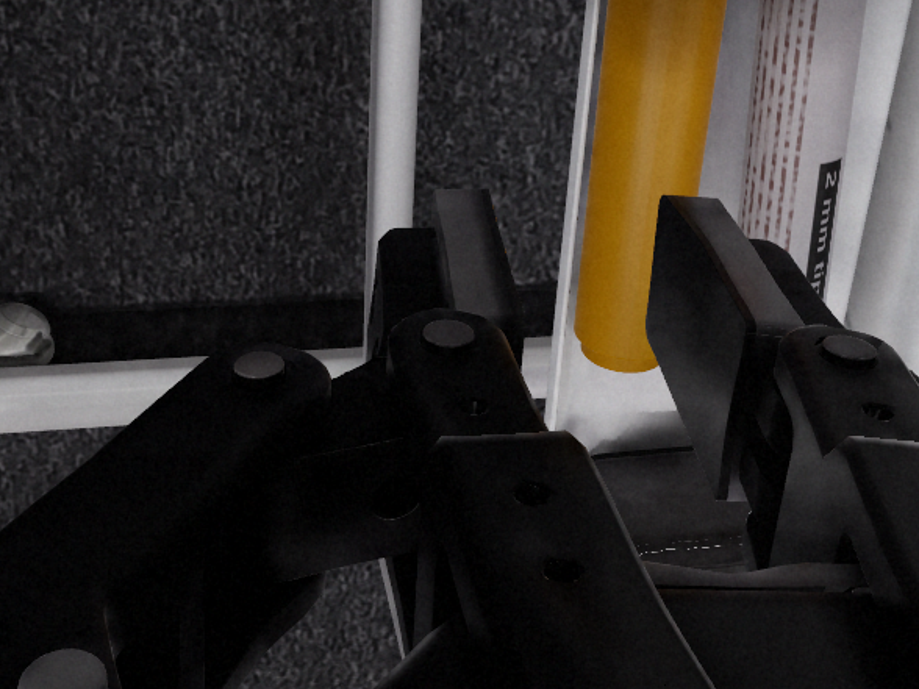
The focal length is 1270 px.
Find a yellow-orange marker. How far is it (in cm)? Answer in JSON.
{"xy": [668, 47], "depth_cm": 21.2}
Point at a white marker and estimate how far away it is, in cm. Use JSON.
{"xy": [797, 199], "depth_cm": 23.0}
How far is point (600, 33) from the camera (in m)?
0.23
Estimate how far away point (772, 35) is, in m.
0.22
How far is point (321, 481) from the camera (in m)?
0.12
